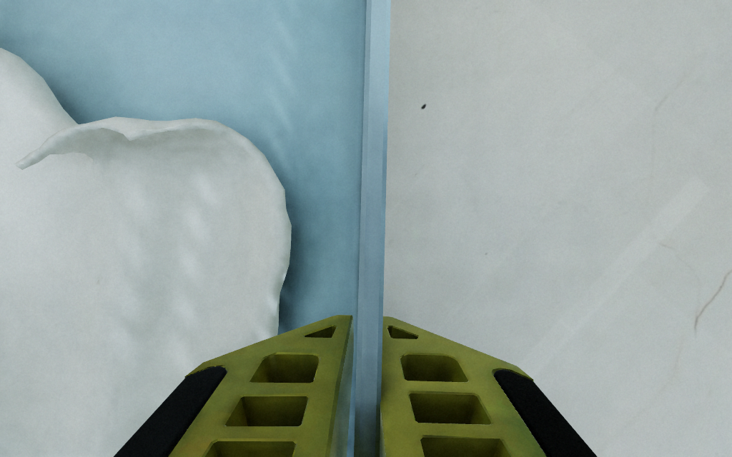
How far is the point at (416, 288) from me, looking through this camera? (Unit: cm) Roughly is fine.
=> 19
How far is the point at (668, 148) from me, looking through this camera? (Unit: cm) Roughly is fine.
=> 18
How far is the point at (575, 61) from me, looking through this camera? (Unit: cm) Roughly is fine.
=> 18
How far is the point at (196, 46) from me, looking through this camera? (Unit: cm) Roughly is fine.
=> 15
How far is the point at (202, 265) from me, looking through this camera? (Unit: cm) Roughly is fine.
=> 13
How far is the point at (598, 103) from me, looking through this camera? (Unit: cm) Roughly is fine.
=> 18
